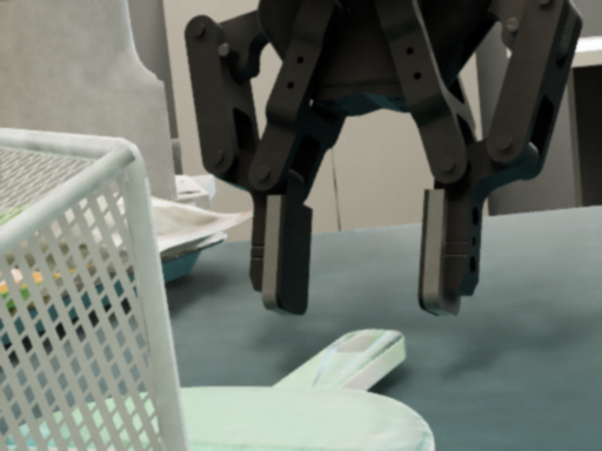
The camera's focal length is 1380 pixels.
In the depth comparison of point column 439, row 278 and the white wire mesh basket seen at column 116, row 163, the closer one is the white wire mesh basket seen at column 116, row 163.
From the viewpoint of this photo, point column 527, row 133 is 42 cm away.
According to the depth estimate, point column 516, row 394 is 41 cm from the camera.
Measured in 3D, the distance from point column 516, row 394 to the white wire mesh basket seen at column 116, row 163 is 20 cm.
